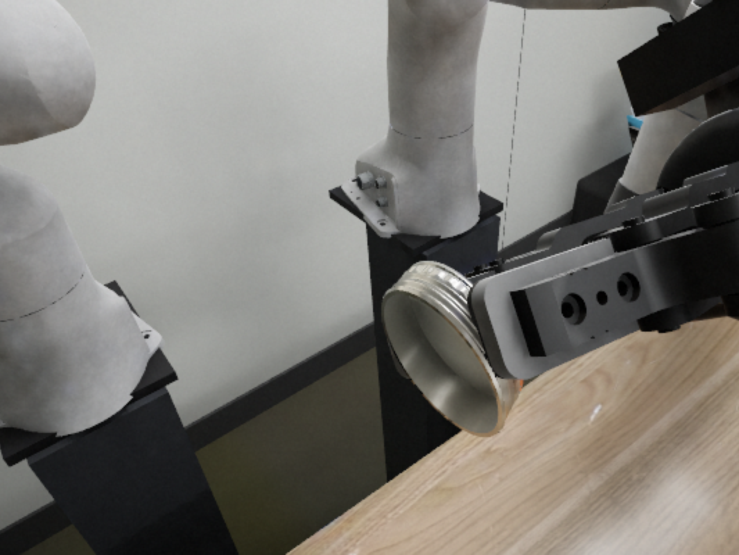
Find the depth of the metal lid located at [438, 318].
(A) 13 inches
(B) 6 inches
(C) 28 inches
-> B
Find the distance between the surface at [51, 63] and the metal lid located at [438, 318].
(A) 22 inches
(B) 15 inches
-> B
Looking at this photo, is the surface at [447, 380] farther from the camera than the surface at [359, 375]?
(A) Yes
(B) No
-> B
At what distance from the camera does the surface at [276, 501] appear?
(A) 58 inches
(B) 40 inches
-> A
How far does the surface at [67, 304] sit from the surface at [447, 380]?
(A) 12 inches
(B) 30 inches
(C) 7 inches
(D) 19 inches
-> D
Which is more close to camera, the surface at [703, 104] or the surface at [244, 497]?
(A) the surface at [244, 497]
(B) the surface at [703, 104]
-> B
By how much does the camera's distance to the surface at [67, 304] exceed its distance to the surface at [51, 63]?
(A) 3 inches
(B) 5 inches
-> B
